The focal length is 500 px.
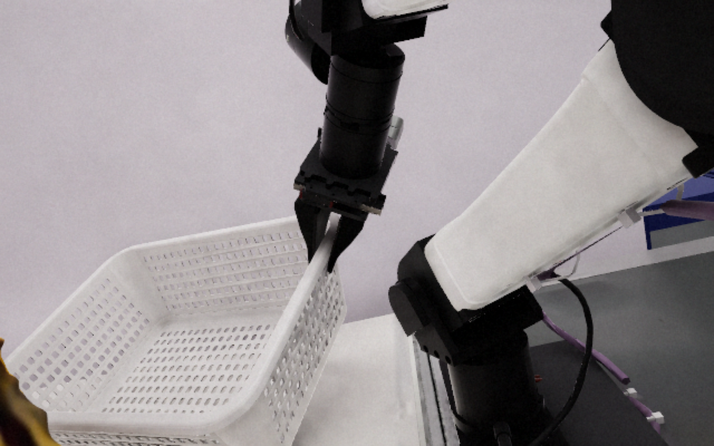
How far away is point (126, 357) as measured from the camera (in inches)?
24.27

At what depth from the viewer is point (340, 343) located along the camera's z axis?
61.7 cm

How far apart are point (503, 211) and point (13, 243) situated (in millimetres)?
730

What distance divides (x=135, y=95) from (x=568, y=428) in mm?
621

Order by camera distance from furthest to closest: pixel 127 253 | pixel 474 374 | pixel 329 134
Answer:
pixel 127 253, pixel 329 134, pixel 474 374

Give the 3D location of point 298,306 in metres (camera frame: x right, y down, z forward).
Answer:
(-0.048, 0.068, 0.407)

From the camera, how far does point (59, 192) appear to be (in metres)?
0.696

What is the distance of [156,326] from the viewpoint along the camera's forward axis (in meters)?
0.662

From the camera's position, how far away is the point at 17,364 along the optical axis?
1.711ft

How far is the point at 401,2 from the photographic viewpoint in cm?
28.3

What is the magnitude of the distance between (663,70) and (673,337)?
1.304ft

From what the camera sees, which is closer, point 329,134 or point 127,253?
point 329,134

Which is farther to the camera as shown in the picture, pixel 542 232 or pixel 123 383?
pixel 123 383

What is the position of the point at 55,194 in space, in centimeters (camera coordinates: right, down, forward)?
(-42.1, -4.0, 69.8)

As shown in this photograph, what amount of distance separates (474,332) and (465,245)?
0.285 ft

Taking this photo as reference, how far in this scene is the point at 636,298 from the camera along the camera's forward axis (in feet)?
1.772

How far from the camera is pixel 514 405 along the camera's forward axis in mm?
347
